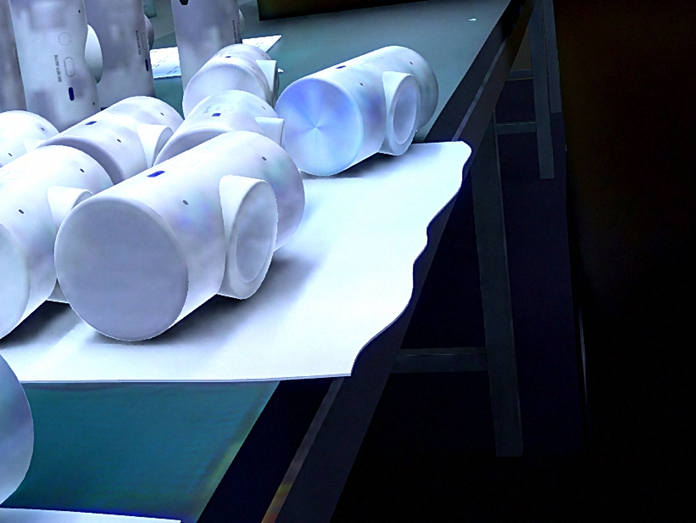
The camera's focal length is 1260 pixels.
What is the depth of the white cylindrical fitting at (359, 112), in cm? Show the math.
Real size ≈ 4.7 cm
Endpoints: (343, 62), (373, 153)
Size in the image = √((373 - 343)² + (153 - 62)²) = 96 px
Distance = focal length · real size / size in the image = 1260 · 4.7 / 96 = 61.7 cm
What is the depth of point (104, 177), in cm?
48.3
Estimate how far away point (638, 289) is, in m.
1.188
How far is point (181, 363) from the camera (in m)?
0.374
